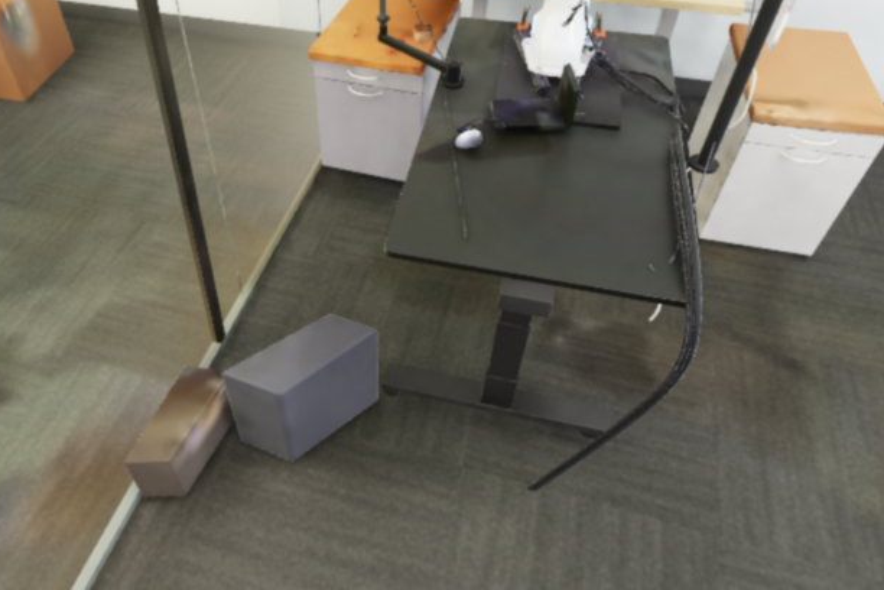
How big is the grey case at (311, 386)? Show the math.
Actual size ≈ 41.9 cm
Edges: (237, 427), (378, 350)
Size in the image = √((378 − 237)² + (427 − 350)²) = 161 px
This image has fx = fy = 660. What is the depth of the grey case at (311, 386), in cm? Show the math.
Depth = focal length × actual size / size in the image = 660 × 41.9 / 161 = 171.8 cm
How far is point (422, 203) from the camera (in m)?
1.43
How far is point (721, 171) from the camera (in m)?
2.14
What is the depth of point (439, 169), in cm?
150.4
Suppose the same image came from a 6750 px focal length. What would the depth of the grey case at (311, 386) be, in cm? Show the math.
Depth = focal length × actual size / size in the image = 6750 × 41.9 / 161 = 1756.7 cm
